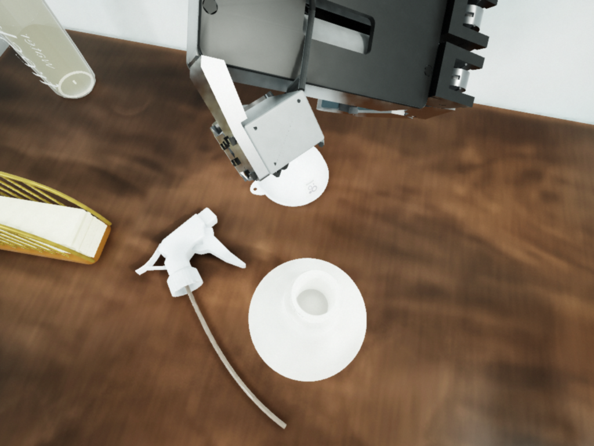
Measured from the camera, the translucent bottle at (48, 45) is 34.6 cm away.
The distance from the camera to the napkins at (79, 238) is 30.0 cm.
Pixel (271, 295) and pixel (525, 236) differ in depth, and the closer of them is pixel (271, 295).
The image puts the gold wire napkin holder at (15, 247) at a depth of 32.4 cm.
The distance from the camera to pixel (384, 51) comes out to 15.5 cm.
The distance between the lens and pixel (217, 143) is 39.2 cm.
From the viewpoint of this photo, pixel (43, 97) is 41.5 cm away.
